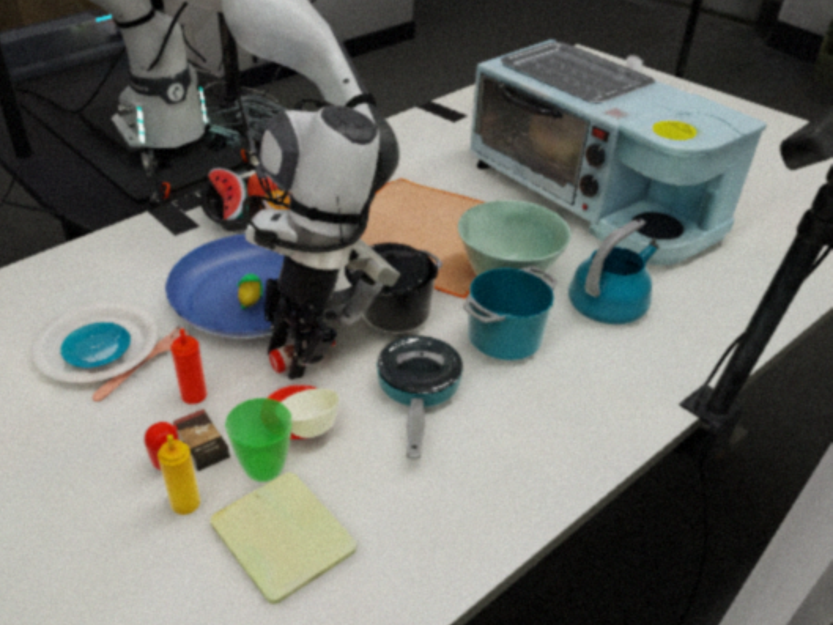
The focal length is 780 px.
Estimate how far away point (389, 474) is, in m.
0.930
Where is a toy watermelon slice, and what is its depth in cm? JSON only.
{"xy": [233, 186], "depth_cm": 135.3}
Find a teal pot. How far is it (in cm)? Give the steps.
Position in the image: (517, 331)
Edge pixels: (466, 300), (547, 321)
Apparent size = √((547 − 466)² + (321 − 300)²) = 84 px
Real size ≈ 11.2 cm
Depth = focal length × real size / apparent size = 780 × 11.2 / 84 = 104.0 cm
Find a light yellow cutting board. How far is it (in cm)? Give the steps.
Position in the image: (273, 548)
Edge pixels: (241, 566), (322, 504)
Apparent size = √((322 − 241)² + (566 − 504)²) = 102 px
Real size ≈ 11.6 cm
Depth = focal length × real size / apparent size = 780 × 11.6 / 102 = 88.7 cm
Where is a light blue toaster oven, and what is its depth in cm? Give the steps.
Position in the image: (610, 151)
Edge pixels: (472, 111), (738, 201)
Apparent size = √((738 − 472)² + (201 − 111)²) = 281 px
Real size ≈ 47.1 cm
Depth = focal length × real size / apparent size = 780 × 47.1 / 281 = 130.7 cm
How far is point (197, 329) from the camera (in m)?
1.145
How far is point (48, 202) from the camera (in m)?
1.517
